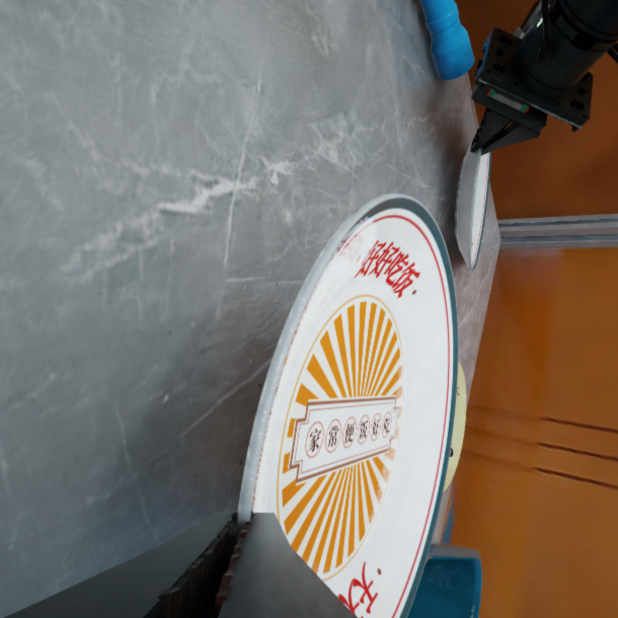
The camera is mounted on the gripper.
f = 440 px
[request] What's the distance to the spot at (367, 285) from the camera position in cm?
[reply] 16.8 cm.
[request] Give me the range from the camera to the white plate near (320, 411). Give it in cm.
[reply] 14.5 cm.
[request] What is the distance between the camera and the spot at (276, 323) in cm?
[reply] 26.4 cm.
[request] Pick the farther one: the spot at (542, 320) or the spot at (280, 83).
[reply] The spot at (542, 320).
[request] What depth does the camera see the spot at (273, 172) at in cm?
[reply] 25.4 cm.
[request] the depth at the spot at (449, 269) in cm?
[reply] 20.6 cm.
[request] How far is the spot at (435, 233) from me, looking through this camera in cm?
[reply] 18.4 cm.
